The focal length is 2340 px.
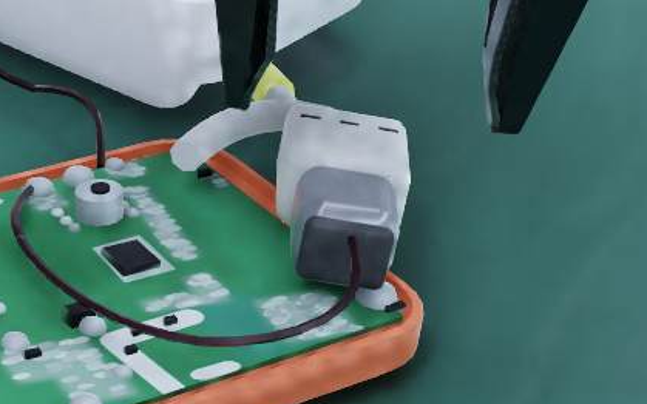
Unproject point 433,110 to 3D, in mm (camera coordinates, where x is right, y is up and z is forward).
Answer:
(19, 16, 413)

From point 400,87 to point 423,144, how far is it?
21 millimetres

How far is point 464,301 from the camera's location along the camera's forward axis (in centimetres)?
35.8

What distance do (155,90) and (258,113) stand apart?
3.2 cm

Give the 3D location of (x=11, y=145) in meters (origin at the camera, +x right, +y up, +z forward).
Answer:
(-0.051, 0.009, 0.380)

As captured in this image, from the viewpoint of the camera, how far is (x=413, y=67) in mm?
427

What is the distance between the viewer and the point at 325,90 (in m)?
0.41

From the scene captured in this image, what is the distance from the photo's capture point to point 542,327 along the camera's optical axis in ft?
1.16

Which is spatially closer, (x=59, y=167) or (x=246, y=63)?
(x=246, y=63)

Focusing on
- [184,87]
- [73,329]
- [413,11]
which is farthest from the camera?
[413,11]

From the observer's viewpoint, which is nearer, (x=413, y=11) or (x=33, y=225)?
(x=33, y=225)

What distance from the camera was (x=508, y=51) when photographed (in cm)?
32.9

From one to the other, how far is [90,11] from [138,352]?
0.293ft

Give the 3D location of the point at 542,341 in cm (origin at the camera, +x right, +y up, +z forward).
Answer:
(3.3, -2.1, 35.1)

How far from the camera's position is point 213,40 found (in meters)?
0.38

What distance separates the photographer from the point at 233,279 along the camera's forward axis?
1.102 feet

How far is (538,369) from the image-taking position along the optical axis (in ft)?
1.13

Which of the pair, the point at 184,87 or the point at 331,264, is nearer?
the point at 331,264

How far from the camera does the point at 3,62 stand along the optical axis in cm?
40.6

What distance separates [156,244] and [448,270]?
0.05 meters

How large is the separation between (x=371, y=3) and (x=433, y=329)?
4.54 inches

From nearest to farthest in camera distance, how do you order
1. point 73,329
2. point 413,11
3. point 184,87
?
1. point 73,329
2. point 184,87
3. point 413,11
